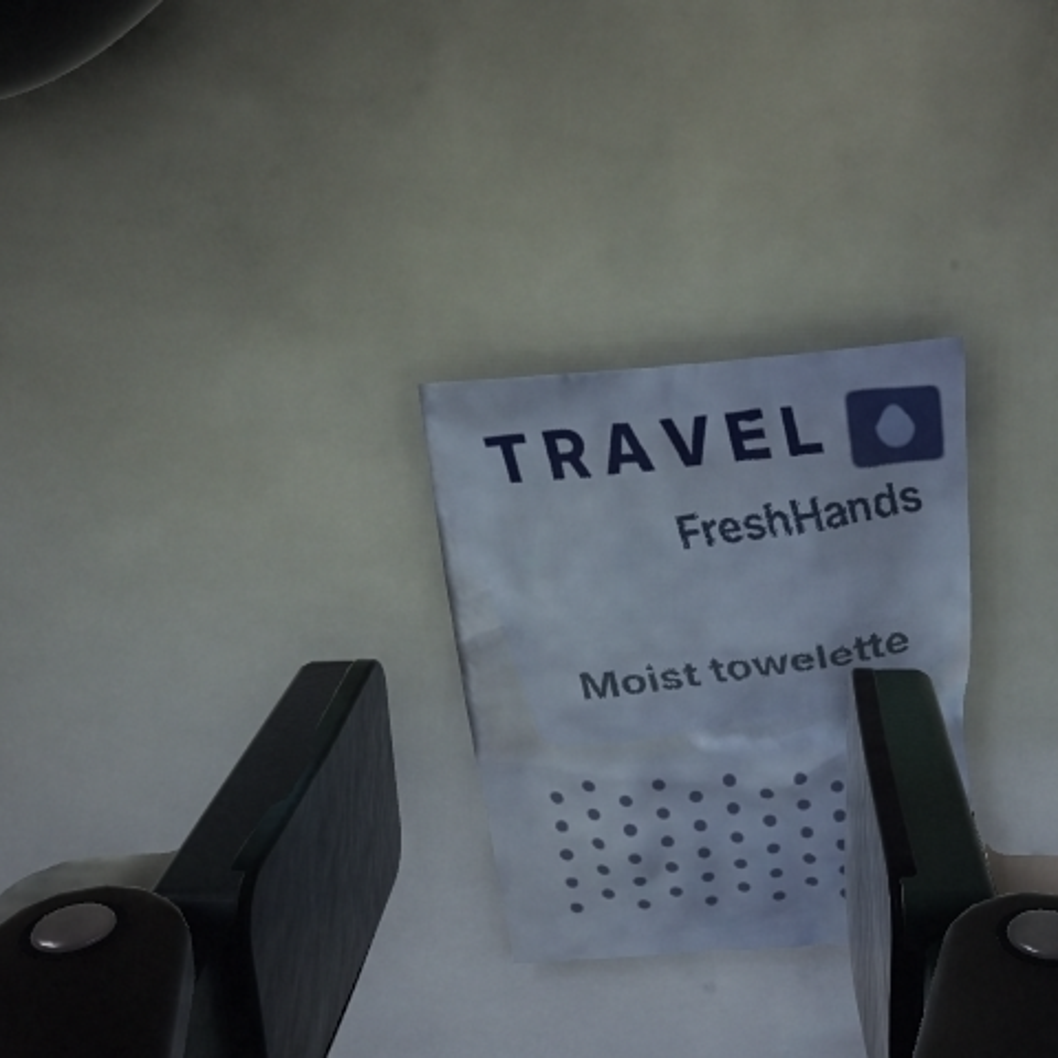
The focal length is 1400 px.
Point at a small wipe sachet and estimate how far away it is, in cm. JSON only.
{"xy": [713, 735], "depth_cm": 16.4}
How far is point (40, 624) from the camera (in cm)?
16.3
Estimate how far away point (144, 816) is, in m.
0.171
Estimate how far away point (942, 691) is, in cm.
16.6
